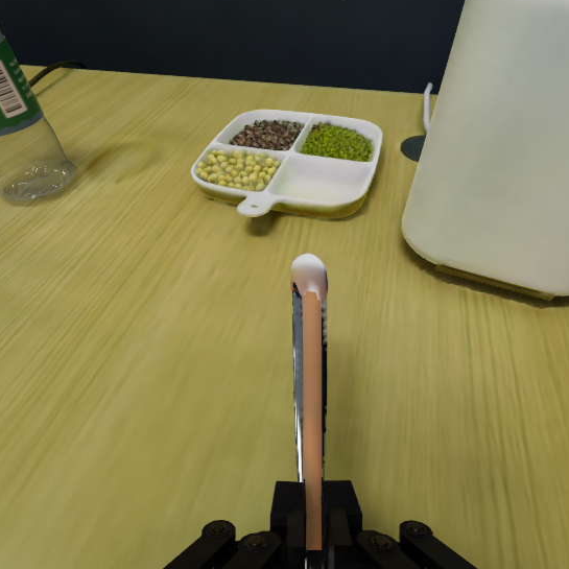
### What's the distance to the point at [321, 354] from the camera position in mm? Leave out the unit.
132

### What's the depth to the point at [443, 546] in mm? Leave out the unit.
77

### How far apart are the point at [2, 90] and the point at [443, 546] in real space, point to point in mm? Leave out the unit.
374

